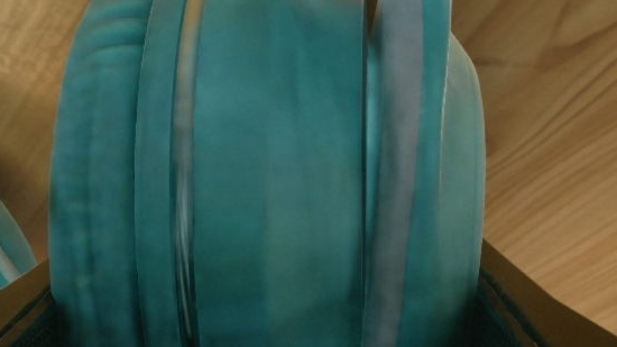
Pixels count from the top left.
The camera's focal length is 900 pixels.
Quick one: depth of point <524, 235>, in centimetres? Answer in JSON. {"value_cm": 21.2}
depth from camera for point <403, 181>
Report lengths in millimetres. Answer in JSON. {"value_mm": 107}
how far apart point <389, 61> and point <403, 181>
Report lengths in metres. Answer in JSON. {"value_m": 0.014}
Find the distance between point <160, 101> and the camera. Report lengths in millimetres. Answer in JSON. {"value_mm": 103}
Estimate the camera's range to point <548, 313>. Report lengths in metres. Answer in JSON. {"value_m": 0.104}
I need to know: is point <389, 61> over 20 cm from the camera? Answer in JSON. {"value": false}
